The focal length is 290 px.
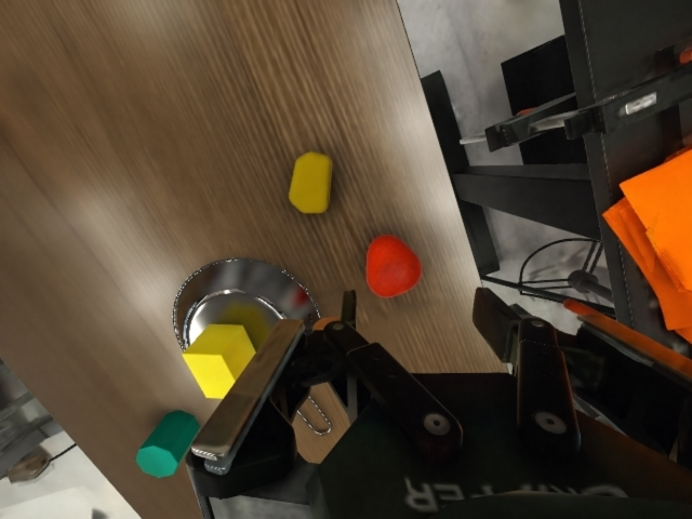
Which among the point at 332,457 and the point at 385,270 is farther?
the point at 385,270

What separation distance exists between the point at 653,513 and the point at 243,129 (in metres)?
0.247

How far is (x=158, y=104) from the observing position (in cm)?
21.4

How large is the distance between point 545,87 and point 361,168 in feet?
2.348

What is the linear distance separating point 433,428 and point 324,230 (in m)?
0.186

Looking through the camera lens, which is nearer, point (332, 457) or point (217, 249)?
point (332, 457)

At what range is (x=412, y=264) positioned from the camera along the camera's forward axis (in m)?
0.206

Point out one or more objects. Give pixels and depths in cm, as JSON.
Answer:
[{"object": "clamp", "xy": [520, 125], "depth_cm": 24.7}, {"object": "teal octagonal prism", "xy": [168, 454], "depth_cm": 26.3}, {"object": "red rounded toy", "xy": [397, 266], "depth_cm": 20.3}]

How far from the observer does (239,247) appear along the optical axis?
0.803 feet

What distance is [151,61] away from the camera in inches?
8.09

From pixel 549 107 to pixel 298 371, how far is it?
280 millimetres

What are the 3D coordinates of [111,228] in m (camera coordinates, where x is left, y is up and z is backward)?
(0.194, 0.026, -0.244)

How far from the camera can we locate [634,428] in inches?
3.66

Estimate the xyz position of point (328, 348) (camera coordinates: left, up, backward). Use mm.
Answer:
(7, -35, -114)

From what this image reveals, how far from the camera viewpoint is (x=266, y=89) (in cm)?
20.8

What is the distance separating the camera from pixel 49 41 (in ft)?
0.670

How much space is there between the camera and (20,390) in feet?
3.969
